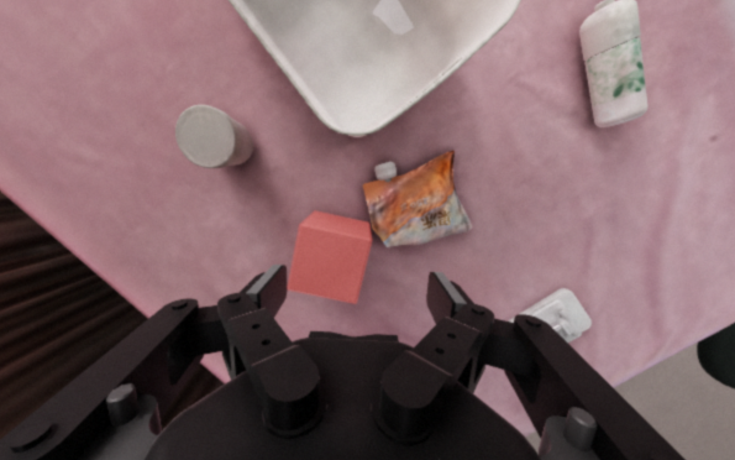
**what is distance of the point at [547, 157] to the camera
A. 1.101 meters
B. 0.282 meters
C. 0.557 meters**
B. 0.282 meters

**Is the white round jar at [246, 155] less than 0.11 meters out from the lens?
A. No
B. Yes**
A. No

